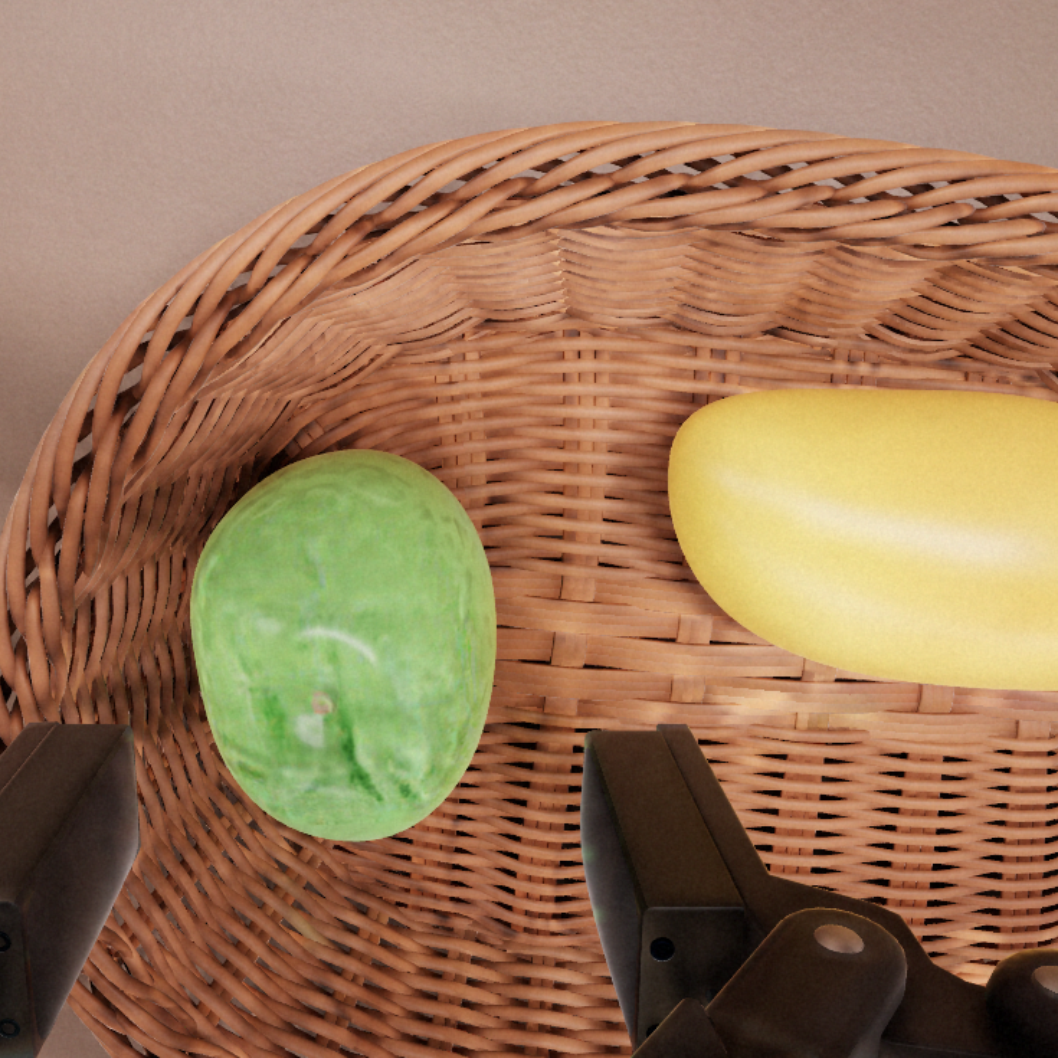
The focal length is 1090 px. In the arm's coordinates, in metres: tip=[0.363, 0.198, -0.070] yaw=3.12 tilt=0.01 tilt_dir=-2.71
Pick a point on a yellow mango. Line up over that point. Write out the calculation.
Yellow mango: pixel (1001, 530)
Where the gripper would land: (371, 699)
Gap right in the image ≈ 0.119 m
Gap up in the image ≈ 0.027 m
Image right, in the arm's axes = (cos(yaw), sin(yaw)) = (cos(3.12), sin(3.12)) = (-1.000, 0.022)
Image up, in the arm's axes = (-sin(yaw), cos(yaw)) = (-0.022, -1.000)
Move = gap right · image right + gap up · image up = 0.119 · (-1.000, 0.022) + 0.027 · (-0.022, -1.000) = (-0.120, -0.024) m
Goal = tip + move = (0.363, 0.198) + (-0.120, -0.024) = (0.243, 0.174) m
Length of the move = √((-0.120)² + (-0.024)²) = 0.122 m
Lined up before moving (within 0.02 m)? 0.122 ≥ 0.02, so no
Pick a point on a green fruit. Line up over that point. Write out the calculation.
Green fruit: pixel (340, 595)
Where the gripper would land: (371, 699)
Gap right in the image ≈ -0.006 m
Gap up in the image ≈ 0.019 m
Image right, in the arm's axes = (cos(yaw), sin(yaw)) = (cos(3.12), sin(3.12)) = (-1.000, 0.022)
Image up, in the arm's axes = (-sin(yaw), cos(yaw)) = (-0.022, -1.000)
Move = gap right · image right + gap up · image up = -0.006 · (-1.000, 0.022) + 0.019 · (-0.022, -1.000) = (0.006, -0.019) m
Goal = tip + move = (0.363, 0.198) + (0.006, -0.019) = (0.369, 0.179) m
Length of the move = √(0.006² + (-0.019)²) = 0.01992 m
Lined up before moving (within 0.02 m)? 0.01992 < 0.02, so yes
